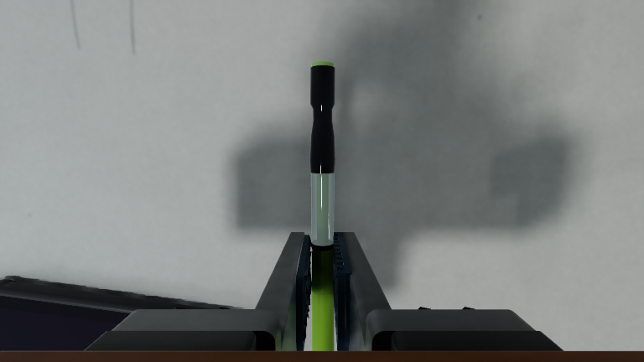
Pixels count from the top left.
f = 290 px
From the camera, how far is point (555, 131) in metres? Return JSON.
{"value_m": 0.157}
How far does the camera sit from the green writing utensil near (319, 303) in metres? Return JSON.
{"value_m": 0.115}
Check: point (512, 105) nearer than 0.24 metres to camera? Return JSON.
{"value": true}
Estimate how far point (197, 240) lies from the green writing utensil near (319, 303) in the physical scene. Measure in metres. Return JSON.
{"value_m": 0.087}
